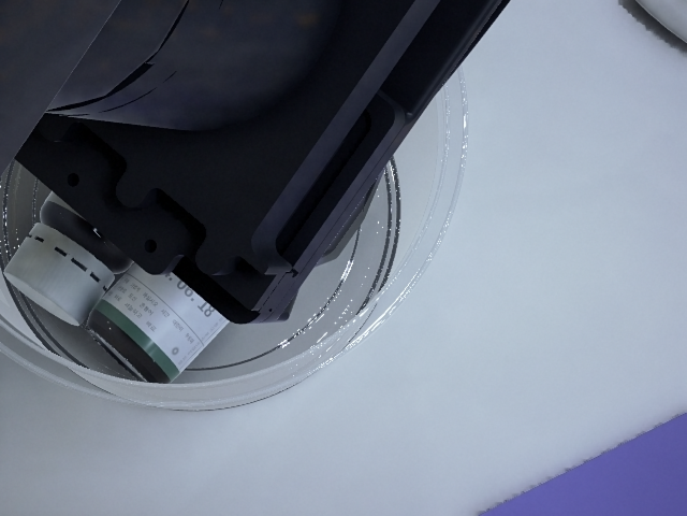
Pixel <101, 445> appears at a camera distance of fifty-seven centimetres.
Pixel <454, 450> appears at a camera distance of fifty-seven centimetres.
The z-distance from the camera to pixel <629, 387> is fifty-seven centimetres.
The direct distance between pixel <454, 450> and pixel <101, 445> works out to eight centimetres.
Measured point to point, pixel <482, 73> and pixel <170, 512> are thirteen centimetres apart.
